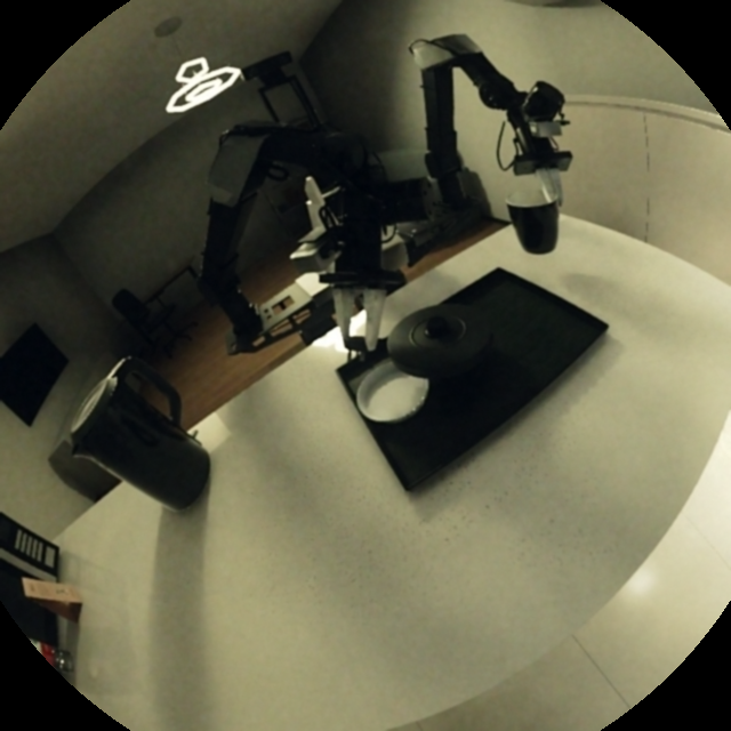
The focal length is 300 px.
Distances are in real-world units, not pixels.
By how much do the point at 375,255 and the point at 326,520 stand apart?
1.090 ft

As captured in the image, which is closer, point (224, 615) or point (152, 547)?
point (224, 615)

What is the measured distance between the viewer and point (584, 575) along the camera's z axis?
17.6 centimetres

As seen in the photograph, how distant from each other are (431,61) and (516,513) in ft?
2.572

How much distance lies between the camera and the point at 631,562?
15.7 centimetres

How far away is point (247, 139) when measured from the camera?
29.1cm

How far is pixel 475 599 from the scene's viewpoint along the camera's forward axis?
208 mm

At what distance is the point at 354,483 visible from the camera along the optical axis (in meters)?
0.348

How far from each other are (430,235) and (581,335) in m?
0.489

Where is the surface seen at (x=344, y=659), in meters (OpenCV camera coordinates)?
(-0.022, 0.299, 0.199)

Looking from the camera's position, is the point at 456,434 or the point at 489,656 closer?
the point at 489,656

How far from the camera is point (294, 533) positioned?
326 millimetres

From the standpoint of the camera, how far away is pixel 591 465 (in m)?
0.243

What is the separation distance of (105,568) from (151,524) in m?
0.215

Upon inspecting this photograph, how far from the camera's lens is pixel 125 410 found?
1.080ft

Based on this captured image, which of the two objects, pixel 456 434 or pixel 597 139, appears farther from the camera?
pixel 597 139

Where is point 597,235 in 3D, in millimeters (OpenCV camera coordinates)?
(515, -287, 478)

